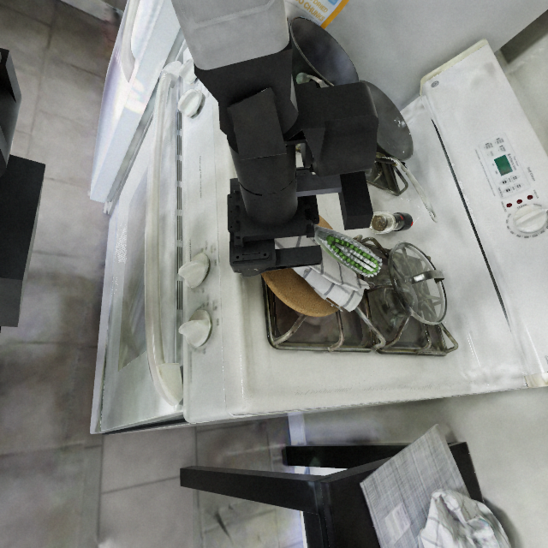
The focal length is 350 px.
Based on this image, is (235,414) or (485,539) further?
(485,539)

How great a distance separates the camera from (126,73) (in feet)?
2.821

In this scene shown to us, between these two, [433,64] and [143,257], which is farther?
[433,64]

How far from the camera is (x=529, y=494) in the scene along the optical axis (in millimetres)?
793

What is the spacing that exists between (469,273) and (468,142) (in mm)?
293

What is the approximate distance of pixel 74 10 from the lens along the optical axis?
165.9 centimetres

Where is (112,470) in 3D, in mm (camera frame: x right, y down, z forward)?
(-495, 603, 1060)

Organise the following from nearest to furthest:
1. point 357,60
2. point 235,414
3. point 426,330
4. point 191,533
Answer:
point 235,414 → point 426,330 → point 357,60 → point 191,533

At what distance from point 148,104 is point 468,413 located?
1.186 metres

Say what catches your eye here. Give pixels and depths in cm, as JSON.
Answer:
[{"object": "glass pot lid", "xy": [408, 271], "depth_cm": 63.6}, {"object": "grey woven placemat", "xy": [417, 473], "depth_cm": 75.2}, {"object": "oven knob", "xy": [527, 220], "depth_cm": 64.7}, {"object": "spice grinder jar", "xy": [394, 223], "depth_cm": 70.5}]

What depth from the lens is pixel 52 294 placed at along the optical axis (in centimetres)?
114.7

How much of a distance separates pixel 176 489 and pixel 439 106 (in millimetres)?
1364

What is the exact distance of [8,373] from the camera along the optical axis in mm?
1004

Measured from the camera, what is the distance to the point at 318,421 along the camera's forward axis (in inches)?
53.60

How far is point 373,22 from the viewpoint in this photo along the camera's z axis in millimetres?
779

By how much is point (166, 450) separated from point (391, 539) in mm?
786

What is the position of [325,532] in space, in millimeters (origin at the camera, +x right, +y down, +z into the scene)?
(94, 471, 630)

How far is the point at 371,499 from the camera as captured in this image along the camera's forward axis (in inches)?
25.82
